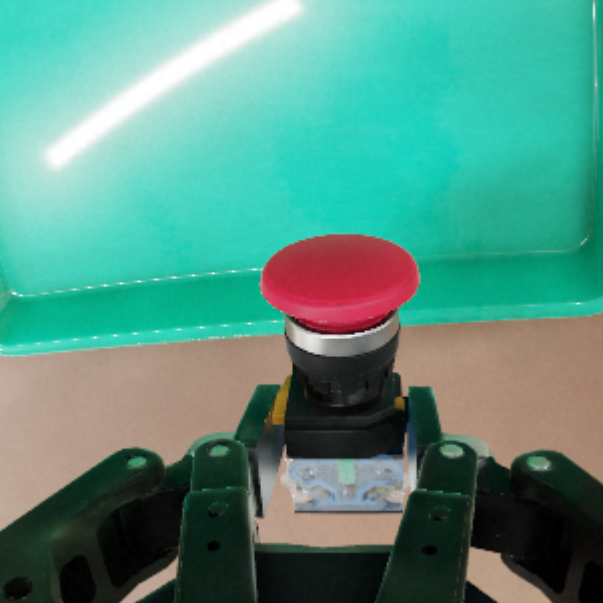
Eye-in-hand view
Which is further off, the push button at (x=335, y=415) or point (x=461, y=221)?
Point (x=461, y=221)
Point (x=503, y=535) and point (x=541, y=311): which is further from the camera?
Point (x=541, y=311)
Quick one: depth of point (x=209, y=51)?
21.3 centimetres
